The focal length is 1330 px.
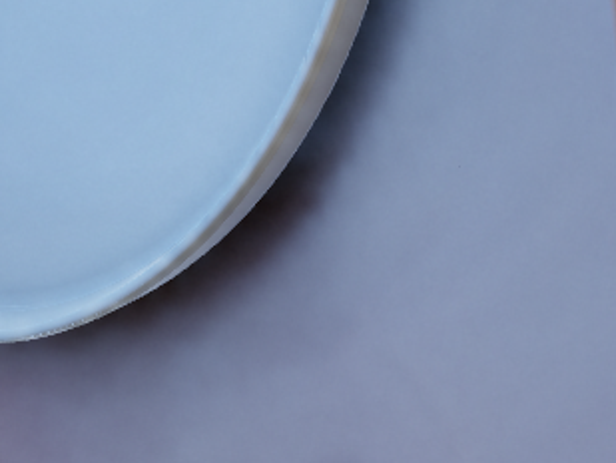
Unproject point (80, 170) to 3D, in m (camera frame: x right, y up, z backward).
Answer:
(-0.056, 0.015, -0.331)

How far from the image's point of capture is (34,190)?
34.1cm

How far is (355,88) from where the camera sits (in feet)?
0.96

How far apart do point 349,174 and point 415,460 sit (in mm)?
65

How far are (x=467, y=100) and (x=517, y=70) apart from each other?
1.3 centimetres

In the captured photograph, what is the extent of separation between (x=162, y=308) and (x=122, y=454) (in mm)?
41

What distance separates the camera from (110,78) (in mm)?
323

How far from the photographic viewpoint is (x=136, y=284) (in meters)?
0.30

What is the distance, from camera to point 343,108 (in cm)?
29.4

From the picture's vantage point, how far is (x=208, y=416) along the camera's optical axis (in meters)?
0.33

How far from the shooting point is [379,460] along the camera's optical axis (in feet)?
0.98

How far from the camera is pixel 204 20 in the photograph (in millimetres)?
305

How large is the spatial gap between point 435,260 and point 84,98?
10.0 centimetres

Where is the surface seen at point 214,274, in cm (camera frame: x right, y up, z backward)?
(-2.2, -1.0, -32.0)

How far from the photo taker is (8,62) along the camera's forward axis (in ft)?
1.12

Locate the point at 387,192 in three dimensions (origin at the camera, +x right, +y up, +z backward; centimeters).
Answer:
(1.7, 0.8, -29.0)
